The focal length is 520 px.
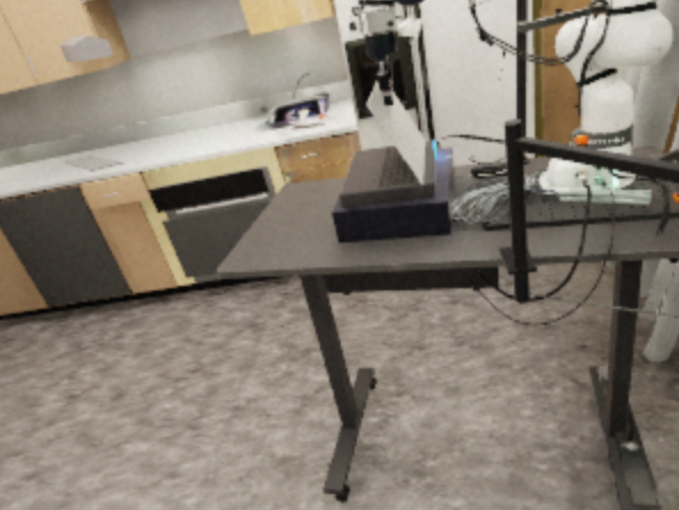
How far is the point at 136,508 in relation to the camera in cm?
201.1

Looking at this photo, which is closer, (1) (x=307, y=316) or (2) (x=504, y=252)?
(2) (x=504, y=252)

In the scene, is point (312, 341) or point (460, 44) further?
point (312, 341)

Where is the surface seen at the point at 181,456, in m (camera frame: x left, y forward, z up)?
(0.668, 2.195, -0.854)

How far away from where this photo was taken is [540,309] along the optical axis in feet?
8.20

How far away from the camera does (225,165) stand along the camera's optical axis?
288.2cm

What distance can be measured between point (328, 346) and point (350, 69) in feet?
4.39

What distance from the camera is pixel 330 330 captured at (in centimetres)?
179.2

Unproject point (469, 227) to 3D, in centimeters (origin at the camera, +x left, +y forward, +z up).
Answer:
(-33.6, 134.5, 7.0)

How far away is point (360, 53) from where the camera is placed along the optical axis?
94.65 inches

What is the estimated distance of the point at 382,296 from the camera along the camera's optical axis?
113.91 inches

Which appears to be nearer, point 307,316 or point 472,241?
point 472,241

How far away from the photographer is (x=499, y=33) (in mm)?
2337

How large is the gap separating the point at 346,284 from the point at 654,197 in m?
0.80

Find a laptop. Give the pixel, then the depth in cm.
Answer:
(382, 174), 141.3 cm

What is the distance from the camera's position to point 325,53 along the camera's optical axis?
3.16 m

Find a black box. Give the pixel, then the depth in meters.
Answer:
(412, 216), 1.327 meters

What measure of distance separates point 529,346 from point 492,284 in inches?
44.73

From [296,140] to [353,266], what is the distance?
1.62 m
